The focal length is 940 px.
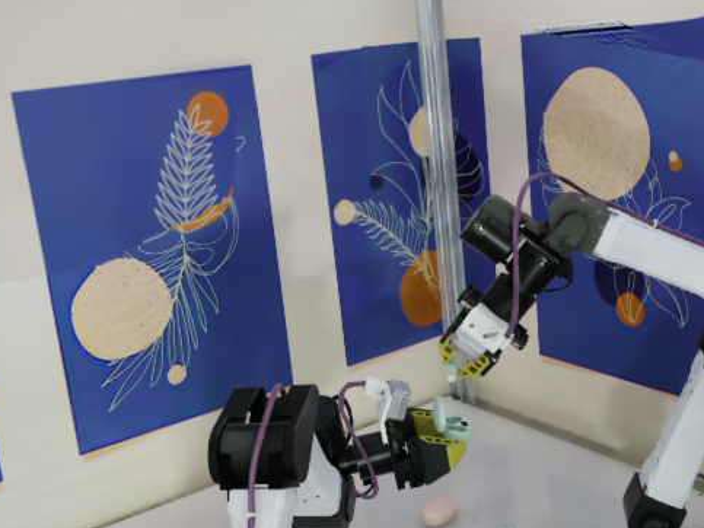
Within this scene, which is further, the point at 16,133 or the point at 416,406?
the point at 416,406

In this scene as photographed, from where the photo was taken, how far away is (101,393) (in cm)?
160.1

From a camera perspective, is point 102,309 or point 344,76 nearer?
point 102,309

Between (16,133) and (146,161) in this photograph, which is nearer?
(16,133)

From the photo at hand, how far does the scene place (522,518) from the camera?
1.475 m

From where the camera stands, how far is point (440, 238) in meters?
1.955

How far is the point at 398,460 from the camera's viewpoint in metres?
1.205

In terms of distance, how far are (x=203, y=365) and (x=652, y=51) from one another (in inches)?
36.78

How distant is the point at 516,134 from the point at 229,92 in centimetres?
53.6

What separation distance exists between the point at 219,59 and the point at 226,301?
431 mm

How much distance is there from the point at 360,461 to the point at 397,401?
96mm

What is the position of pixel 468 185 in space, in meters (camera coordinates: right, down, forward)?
(0.237, -0.158, 1.896)

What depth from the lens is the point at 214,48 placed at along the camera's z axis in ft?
5.361

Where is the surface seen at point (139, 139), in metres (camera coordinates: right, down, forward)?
(-0.356, -0.209, 1.580)

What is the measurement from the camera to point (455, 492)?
5.201ft

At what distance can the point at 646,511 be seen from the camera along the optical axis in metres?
1.190

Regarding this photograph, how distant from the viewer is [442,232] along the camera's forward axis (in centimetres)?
193.6
